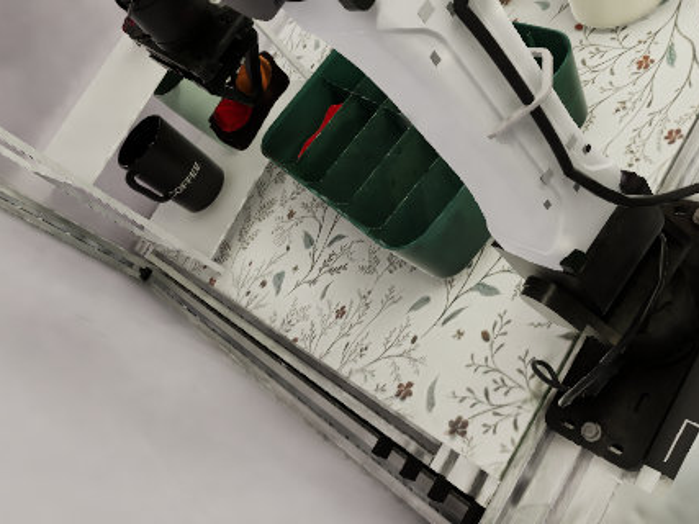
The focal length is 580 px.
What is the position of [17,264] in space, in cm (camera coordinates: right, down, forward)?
(-30.7, 0.2, 54.0)

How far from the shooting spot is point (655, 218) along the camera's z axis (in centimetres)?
32.4

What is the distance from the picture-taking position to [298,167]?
2.169 feet

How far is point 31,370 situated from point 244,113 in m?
0.318

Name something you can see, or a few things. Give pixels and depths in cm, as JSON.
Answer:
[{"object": "black mug", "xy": [203, 179], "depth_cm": 76.2}, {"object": "white shelf", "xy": [85, 143], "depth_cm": 67.9}]

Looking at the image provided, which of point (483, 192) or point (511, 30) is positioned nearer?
point (511, 30)

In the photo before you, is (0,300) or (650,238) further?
(0,300)

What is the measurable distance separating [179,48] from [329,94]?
10.58 inches

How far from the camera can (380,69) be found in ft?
0.774

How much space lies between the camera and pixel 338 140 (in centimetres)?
67.1

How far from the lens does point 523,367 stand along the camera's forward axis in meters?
0.458

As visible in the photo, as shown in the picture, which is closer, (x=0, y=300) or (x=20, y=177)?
(x=0, y=300)

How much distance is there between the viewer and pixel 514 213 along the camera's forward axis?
0.293 metres

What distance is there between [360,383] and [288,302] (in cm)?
15.4

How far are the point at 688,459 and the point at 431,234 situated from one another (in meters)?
0.237

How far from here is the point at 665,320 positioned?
346mm

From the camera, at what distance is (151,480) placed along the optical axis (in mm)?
271

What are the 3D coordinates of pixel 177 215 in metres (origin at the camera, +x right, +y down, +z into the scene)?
(-0.245, -0.067, 0.829)
